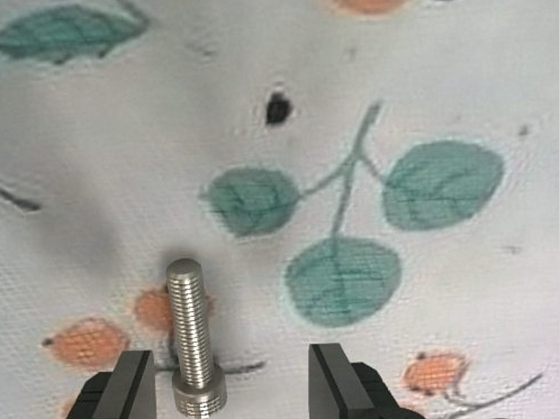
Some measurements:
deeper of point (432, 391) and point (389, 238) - Point (432, 391)
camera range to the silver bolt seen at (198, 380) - 0.186 metres
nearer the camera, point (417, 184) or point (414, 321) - Point (417, 184)
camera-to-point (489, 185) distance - 0.177 metres
